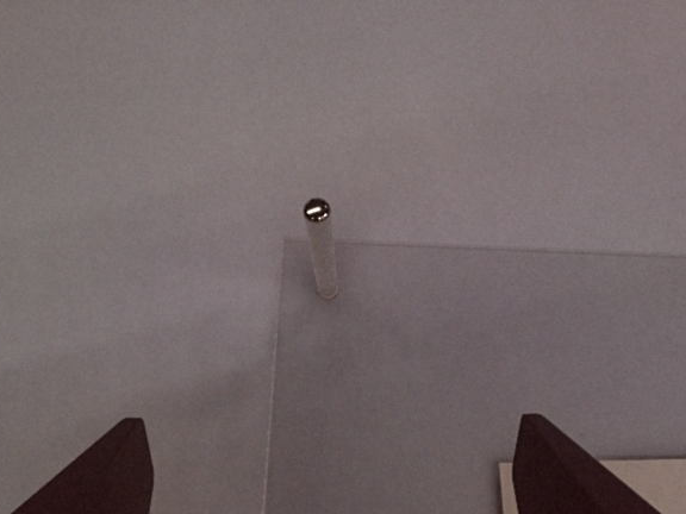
**What depth would a depth sensor at the camera report for the spot at (241, 512)? In centimetres, please. Return JSON.**
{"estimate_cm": 19}

**When you look at this picture and think about how far things are from the camera, which would you say is nearer, the spot at (355, 43) or the spot at (151, 380)? Return JSON.**
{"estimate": "spot at (151, 380)"}

**From this vantage point, how far off is the spot at (154, 319)? In centimetres, please. Return JSON.**
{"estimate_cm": 21}

**Depth of the spot at (609, 86) from the viewer? In centimetres, please. Return JSON.**
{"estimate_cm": 23}

**How far away from the viewer does the spot at (267, 23) sit? In centimetres, please. Return JSON.**
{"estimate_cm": 24}

**Depth of the spot at (471, 56) from the viewer? In centimetres, please. Return JSON.**
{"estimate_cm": 24}

